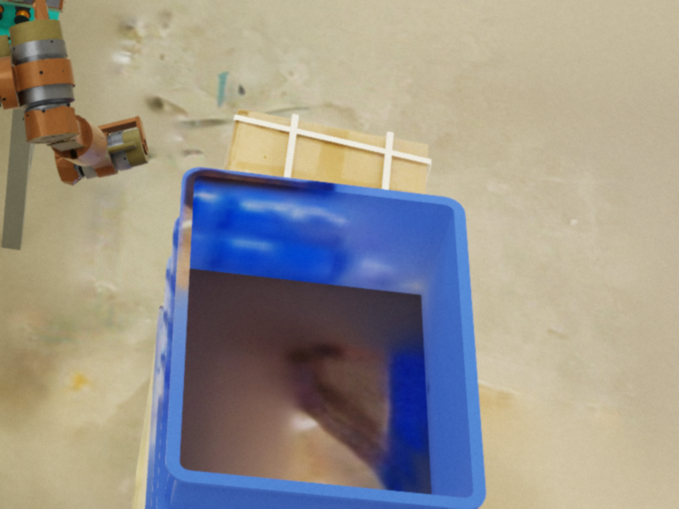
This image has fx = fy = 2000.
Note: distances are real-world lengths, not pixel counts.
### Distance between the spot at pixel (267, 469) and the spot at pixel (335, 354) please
The Euclidean distance from the spot at pixel (267, 469) to the spot at pixel (335, 354) measures 0.28 metres.

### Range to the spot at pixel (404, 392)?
The estimated depth of the spot at pixel (404, 392) from the camera is 3.37 metres.

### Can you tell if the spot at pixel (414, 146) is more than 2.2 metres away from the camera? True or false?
True

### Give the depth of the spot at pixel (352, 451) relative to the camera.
Relative to the camera, the spot at pixel (352, 451) sits at a depth of 3.27 metres.

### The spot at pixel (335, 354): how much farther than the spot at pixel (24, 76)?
The camera's distance to the spot at pixel (335, 354) is greater than its distance to the spot at pixel (24, 76) by 0.61 metres.

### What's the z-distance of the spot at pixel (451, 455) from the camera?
From the lens, the spot at pixel (451, 455) is about 3.15 metres away.

